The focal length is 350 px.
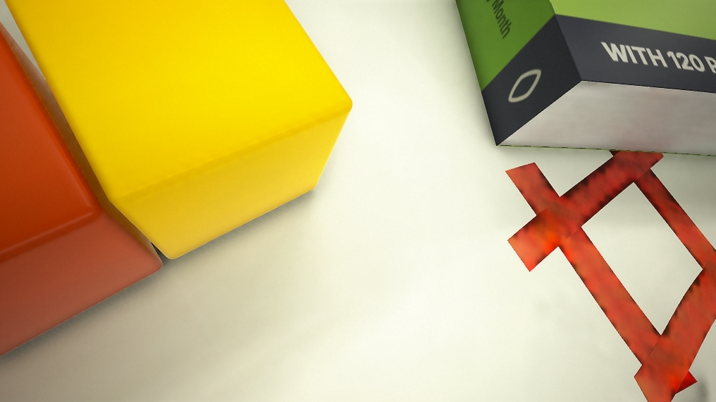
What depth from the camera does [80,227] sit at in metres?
0.055

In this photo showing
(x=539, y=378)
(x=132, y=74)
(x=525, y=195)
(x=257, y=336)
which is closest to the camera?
(x=132, y=74)

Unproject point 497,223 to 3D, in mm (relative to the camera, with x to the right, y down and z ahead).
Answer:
(54, 9, 138)

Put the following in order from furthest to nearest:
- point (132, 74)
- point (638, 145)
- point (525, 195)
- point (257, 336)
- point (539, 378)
point (638, 145) > point (525, 195) > point (539, 378) > point (257, 336) > point (132, 74)

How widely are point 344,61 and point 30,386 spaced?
13.7 centimetres

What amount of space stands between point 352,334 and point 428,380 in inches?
1.09

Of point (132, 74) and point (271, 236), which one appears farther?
point (271, 236)

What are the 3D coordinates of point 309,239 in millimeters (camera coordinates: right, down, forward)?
(-16, 12, 114)

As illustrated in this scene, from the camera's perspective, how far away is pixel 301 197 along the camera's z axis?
118 mm

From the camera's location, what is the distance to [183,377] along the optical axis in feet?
0.302

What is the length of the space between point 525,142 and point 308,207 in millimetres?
99

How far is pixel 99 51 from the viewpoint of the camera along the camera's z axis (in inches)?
2.51

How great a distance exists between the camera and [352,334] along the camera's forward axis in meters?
0.108

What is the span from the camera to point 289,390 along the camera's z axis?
3.85 inches

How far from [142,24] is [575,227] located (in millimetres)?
162

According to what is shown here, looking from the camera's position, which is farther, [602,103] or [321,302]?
[602,103]

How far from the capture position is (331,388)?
0.101m

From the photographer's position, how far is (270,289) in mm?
106

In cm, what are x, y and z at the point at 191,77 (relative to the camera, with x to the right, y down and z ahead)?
(-3.2, -2.3, 6.7)

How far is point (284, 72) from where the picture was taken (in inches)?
2.90

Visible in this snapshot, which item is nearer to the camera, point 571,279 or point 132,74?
point 132,74

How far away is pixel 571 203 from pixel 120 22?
165mm

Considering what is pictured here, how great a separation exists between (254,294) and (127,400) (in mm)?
38
